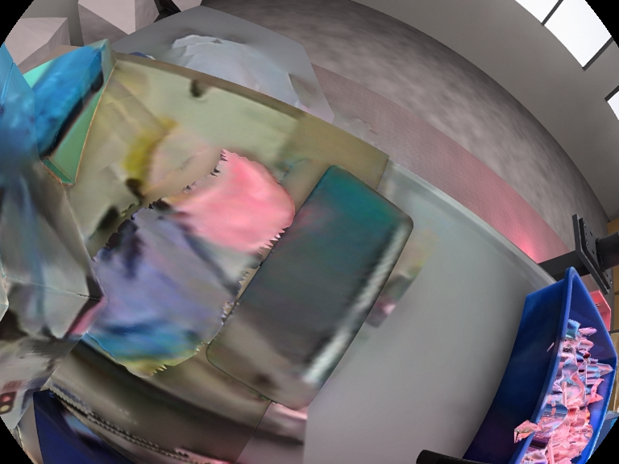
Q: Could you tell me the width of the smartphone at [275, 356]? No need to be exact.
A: 7 centimetres.
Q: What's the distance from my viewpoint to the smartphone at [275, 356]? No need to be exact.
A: 13 centimetres.
